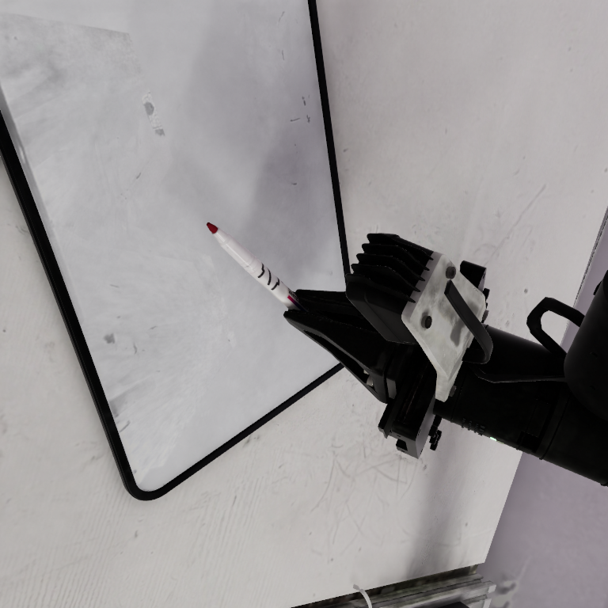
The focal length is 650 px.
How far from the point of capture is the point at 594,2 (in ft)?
2.170

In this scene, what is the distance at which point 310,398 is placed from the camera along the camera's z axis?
510mm

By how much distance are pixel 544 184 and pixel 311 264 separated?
1.135ft

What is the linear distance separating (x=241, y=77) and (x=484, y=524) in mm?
641

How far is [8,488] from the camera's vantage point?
0.353 metres

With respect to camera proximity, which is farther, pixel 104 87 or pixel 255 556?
pixel 255 556

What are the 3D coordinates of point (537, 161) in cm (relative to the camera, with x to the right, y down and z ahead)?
(23.7, -14.6, 66.2)

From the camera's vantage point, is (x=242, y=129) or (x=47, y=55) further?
(x=242, y=129)

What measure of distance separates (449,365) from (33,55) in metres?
0.241

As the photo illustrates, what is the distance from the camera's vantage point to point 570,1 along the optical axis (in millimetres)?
627

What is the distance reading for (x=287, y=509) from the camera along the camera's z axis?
1.725 ft

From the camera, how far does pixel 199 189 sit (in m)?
0.383

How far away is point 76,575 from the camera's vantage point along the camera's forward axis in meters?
0.399

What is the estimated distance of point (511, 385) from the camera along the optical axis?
1.077ft

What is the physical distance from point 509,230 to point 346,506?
1.039 feet

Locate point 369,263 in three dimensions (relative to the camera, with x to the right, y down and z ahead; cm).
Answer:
(2.9, -1.8, 28.6)

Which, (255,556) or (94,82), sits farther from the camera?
(255,556)
